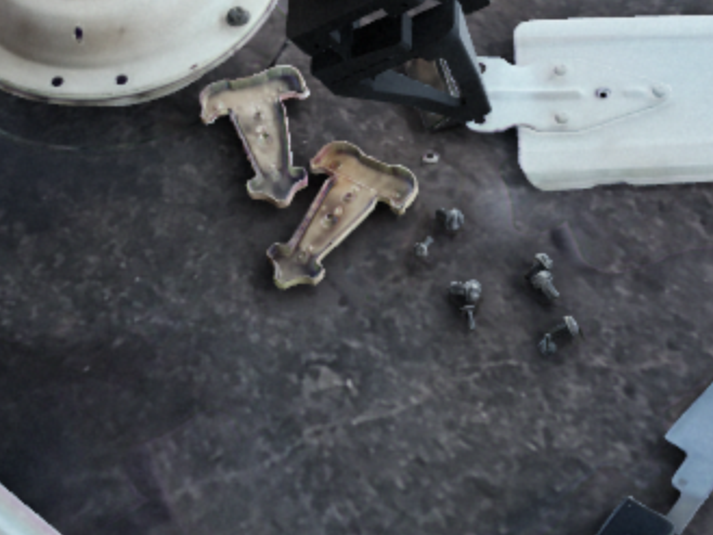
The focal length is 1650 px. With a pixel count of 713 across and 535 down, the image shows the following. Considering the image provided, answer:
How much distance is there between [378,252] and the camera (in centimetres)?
84.0

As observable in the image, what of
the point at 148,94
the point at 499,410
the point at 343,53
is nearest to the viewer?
the point at 343,53

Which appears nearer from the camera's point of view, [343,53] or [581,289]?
[343,53]

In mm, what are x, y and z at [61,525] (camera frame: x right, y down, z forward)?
(-135, 118, 769)

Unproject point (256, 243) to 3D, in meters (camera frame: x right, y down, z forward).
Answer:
(-0.051, -0.012, 0.851)

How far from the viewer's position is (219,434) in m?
0.788

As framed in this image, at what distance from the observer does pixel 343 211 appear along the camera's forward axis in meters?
0.850

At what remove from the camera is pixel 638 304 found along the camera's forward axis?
807 millimetres

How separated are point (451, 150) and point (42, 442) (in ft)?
0.850

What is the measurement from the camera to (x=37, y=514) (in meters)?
0.773

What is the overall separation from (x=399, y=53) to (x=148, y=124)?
25.4 cm

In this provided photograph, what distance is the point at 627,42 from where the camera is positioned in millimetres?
897

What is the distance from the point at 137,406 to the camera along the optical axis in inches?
31.55

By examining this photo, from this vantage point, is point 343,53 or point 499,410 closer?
point 343,53

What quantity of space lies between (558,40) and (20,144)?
29.9 centimetres

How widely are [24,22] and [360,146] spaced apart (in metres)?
0.186

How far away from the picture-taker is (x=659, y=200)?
0.842 metres
